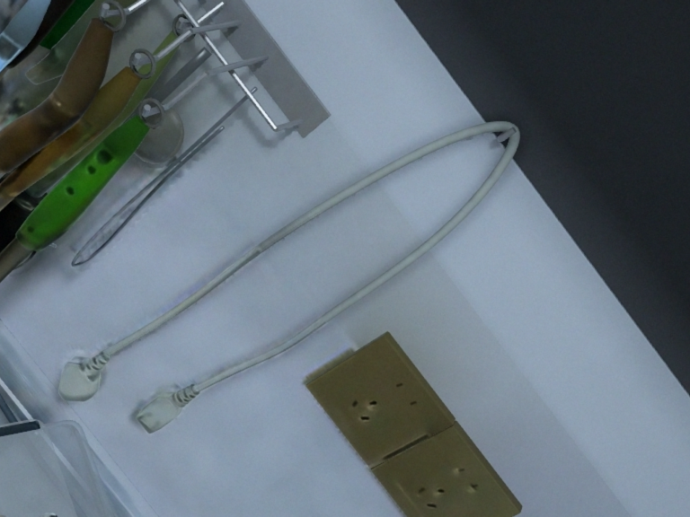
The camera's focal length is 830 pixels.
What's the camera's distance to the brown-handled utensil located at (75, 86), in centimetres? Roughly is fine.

about 50 centimetres

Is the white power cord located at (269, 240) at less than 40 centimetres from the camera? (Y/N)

N

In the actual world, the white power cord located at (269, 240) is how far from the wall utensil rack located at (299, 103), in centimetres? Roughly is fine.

about 11 centimetres

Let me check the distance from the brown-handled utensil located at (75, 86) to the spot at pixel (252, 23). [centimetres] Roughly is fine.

about 14 centimetres

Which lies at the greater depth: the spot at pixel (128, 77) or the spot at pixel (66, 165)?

the spot at pixel (66, 165)

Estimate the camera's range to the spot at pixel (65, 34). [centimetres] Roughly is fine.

about 60 centimetres

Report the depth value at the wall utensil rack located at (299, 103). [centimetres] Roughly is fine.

about 58 centimetres

